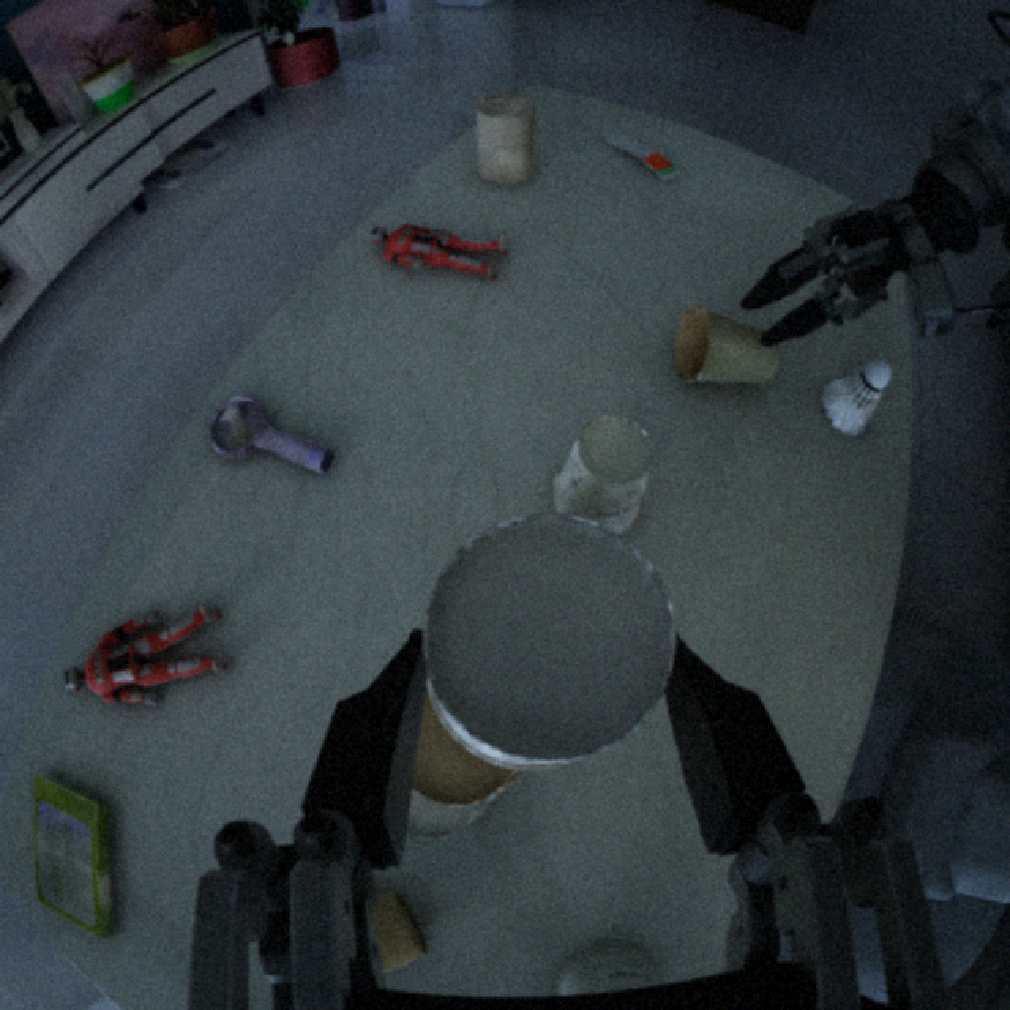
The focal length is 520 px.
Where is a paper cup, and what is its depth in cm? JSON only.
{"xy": [576, 611], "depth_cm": 10.8}
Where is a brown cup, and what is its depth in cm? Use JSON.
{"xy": [696, 335], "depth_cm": 46.4}
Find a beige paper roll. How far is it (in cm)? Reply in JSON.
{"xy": [512, 150], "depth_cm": 53.7}
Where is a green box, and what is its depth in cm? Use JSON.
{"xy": [71, 815], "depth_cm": 28.0}
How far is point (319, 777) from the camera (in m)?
0.075
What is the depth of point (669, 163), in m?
0.606
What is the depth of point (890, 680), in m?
0.509
